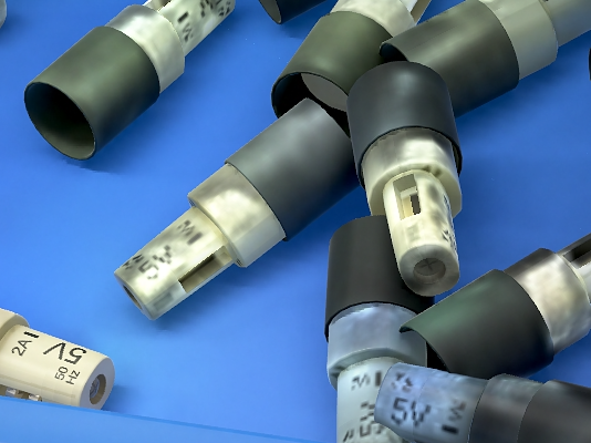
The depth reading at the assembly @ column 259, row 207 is 66.1 centimetres.
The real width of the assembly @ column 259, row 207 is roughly 2.0 centimetres.
